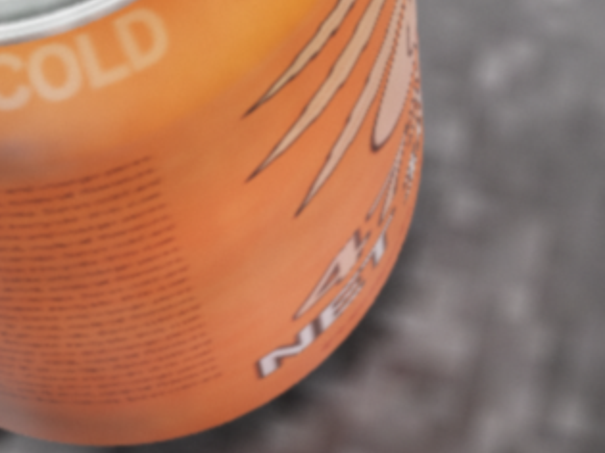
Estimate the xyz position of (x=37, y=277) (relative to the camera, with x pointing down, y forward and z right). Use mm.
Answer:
(4, 402, -23)

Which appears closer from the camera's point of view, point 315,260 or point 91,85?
point 91,85

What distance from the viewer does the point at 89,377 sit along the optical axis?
0.450 meters

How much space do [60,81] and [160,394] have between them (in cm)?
11.2

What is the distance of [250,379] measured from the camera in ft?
1.553

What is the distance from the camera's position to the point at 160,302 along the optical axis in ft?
1.383

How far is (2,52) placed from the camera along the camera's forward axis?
352 mm

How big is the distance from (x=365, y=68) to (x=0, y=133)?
0.177 ft

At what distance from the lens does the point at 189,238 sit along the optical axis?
402 mm

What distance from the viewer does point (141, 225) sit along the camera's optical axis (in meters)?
0.390

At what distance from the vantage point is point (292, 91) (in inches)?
14.94

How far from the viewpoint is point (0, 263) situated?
39.7 centimetres

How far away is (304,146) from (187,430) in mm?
92

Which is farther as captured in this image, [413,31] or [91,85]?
[413,31]

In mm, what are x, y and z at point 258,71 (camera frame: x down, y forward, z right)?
(-12, 365, -3)

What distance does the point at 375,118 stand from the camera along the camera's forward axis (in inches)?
16.70

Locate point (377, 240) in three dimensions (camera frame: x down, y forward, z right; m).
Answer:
(0.001, 0.469, 0.008)

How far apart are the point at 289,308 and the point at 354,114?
46mm

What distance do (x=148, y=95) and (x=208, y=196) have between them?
3.4 cm
